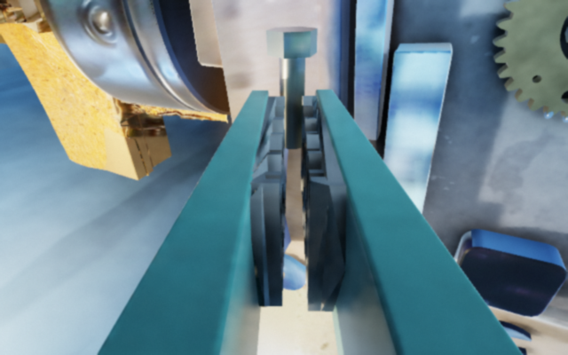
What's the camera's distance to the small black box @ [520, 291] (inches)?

7.1

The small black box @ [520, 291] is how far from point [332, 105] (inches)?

7.5

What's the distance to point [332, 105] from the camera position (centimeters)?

6.4

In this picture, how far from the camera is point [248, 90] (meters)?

0.208

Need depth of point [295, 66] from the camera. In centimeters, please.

6.8

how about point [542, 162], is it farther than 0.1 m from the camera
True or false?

true

